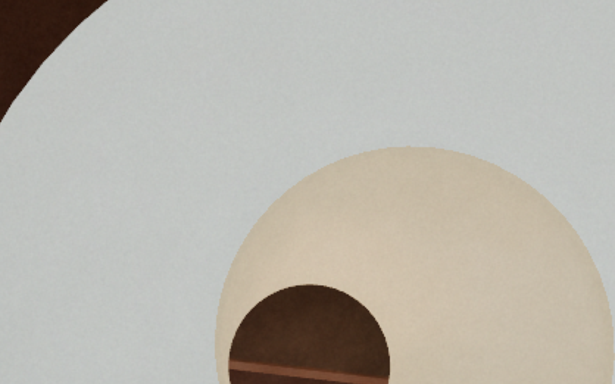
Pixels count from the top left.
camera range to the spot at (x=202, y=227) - 0.101 metres
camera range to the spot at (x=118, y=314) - 0.099 metres
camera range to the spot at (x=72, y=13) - 0.305 metres
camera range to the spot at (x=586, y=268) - 0.101 metres
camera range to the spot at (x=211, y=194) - 0.102 metres
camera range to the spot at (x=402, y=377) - 0.216 metres
